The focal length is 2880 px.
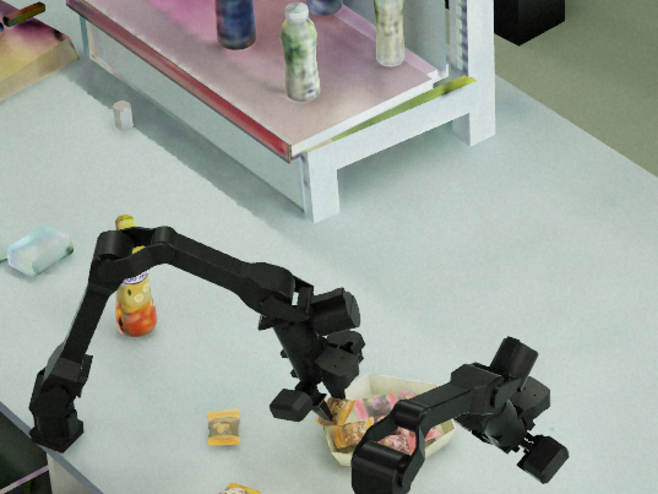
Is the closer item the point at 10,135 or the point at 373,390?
the point at 373,390

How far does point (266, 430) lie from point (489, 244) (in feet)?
1.963

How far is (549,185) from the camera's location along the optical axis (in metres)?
5.051

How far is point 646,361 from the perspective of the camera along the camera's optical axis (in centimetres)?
465.2

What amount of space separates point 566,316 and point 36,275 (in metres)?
0.908

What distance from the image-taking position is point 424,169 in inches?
201.14

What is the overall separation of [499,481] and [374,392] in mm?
287

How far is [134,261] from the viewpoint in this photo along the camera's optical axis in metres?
4.299

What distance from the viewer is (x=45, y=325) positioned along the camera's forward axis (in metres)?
4.807

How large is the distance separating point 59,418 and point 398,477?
0.820 m

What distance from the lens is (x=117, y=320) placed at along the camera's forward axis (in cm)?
476.2

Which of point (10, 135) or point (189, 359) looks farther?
point (10, 135)

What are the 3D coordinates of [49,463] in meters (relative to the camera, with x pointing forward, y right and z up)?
(4.618, -0.449, -0.349)

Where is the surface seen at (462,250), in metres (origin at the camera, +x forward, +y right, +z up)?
(4.913, 0.228, -0.006)

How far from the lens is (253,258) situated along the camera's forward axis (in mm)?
4927

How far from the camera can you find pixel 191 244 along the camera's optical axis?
4323mm

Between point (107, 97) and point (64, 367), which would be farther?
point (107, 97)
